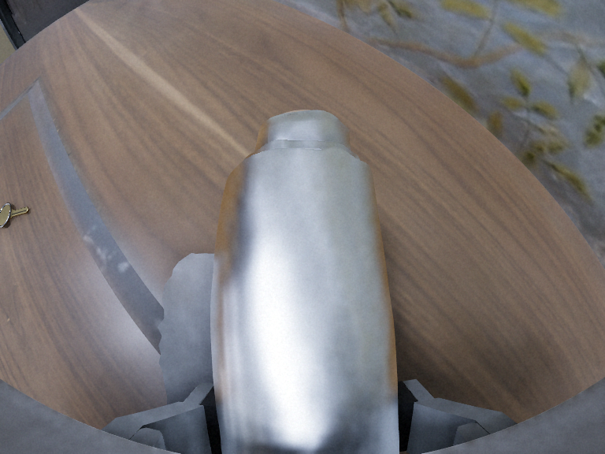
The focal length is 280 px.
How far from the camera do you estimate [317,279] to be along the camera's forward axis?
5.9 cm

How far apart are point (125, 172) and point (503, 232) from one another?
0.820ft

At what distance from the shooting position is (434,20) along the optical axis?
15.0 centimetres

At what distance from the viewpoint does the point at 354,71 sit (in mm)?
202

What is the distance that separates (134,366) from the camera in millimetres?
111

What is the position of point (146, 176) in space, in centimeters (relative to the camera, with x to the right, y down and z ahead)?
(-9.4, -3.0, 15.0)

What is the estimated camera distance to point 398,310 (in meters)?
0.134

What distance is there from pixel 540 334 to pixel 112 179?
0.975 ft

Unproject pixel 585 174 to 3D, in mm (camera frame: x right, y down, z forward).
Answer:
(213, -39, 133)

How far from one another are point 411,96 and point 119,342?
25.6 centimetres

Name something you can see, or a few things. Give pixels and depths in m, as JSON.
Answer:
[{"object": "silver aluminum foil roll", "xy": [295, 359], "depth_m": 0.052}]

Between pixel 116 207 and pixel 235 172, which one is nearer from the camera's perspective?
pixel 235 172

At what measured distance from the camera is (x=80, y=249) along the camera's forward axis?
0.425 ft

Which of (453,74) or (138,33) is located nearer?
(453,74)

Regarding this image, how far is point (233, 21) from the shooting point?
223 mm

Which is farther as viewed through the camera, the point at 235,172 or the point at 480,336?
the point at 480,336

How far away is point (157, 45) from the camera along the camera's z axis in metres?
0.204
